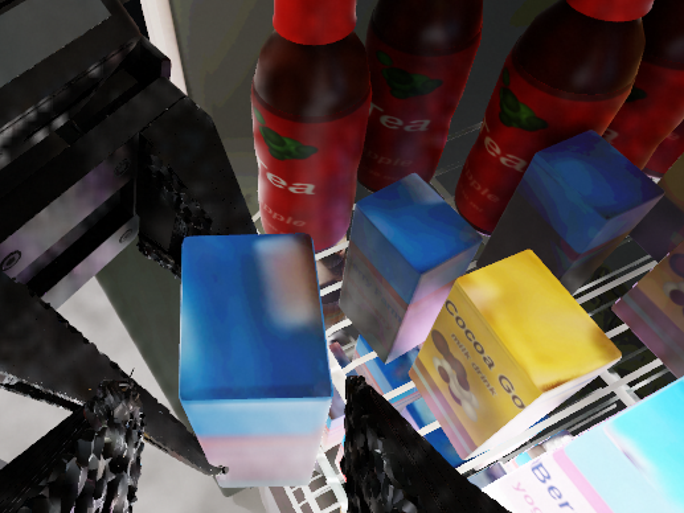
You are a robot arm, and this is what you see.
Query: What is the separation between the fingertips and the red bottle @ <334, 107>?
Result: 14.2 cm
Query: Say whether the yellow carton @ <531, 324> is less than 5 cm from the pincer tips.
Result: Nope
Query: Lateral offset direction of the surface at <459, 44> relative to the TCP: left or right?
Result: Right
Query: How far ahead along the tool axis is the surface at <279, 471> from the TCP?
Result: 2.2 cm
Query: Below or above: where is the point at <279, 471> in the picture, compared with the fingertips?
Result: Below
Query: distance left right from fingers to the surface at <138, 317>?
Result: Left: 12.2 cm
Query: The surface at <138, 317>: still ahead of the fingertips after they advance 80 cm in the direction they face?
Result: Nope
